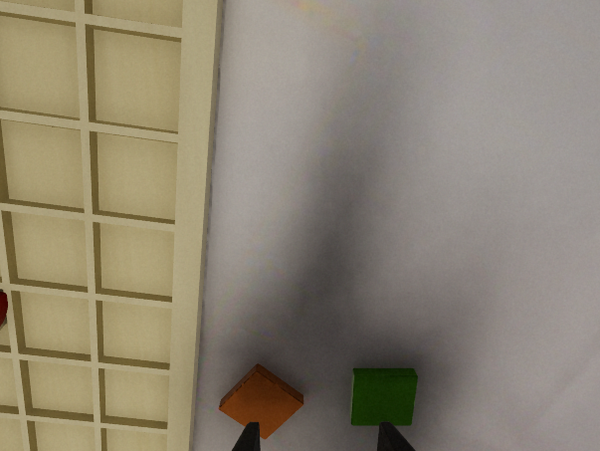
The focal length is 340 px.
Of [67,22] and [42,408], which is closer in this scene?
[67,22]

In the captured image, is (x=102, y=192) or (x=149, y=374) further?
(x=149, y=374)

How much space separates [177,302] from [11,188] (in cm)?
6.6

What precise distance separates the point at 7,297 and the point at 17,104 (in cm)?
6.7

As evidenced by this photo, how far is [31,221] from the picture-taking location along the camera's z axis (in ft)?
0.371

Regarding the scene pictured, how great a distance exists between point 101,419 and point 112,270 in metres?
0.066

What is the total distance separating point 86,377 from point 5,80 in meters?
0.109

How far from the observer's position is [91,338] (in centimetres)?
12.3

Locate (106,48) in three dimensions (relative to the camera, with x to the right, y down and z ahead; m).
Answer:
(-0.057, -0.052, 0.098)

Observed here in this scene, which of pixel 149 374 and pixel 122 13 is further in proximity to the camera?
pixel 149 374

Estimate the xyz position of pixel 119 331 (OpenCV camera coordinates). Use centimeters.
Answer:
(-6.8, 4.0, 12.6)

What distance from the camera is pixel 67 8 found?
95 millimetres

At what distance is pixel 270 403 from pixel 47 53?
14.3 cm

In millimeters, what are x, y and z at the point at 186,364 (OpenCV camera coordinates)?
(-43, 53, 128)

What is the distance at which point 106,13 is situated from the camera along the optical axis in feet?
0.313

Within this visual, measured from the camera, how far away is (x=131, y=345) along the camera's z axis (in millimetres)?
128

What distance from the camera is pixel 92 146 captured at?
104 millimetres

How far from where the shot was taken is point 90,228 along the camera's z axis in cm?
11.1

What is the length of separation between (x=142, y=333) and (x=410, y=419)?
11.2 cm

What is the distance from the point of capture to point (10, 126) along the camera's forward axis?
104 millimetres

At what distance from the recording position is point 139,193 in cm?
11.1
